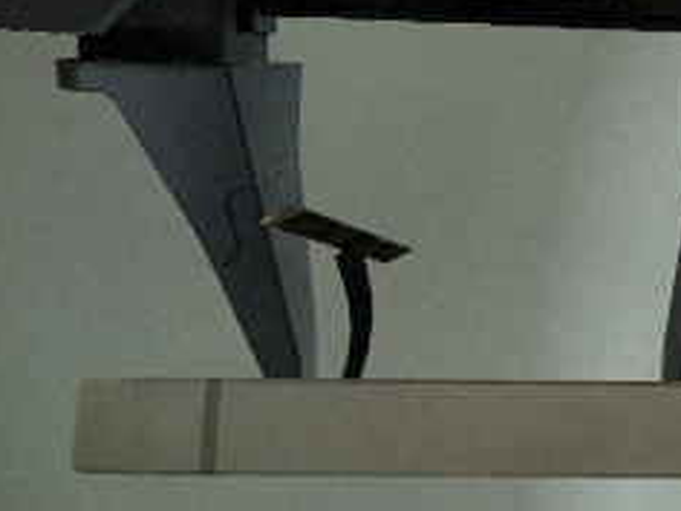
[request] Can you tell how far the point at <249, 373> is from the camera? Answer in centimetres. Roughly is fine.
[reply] 172 cm
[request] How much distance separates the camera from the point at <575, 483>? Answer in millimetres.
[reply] 1550 mm
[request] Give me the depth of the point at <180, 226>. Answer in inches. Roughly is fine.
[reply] 72 in
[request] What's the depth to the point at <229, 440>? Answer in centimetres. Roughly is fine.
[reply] 7 cm
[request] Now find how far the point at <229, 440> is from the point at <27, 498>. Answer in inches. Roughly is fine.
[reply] 71 in
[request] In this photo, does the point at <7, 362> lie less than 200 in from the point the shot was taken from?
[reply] yes
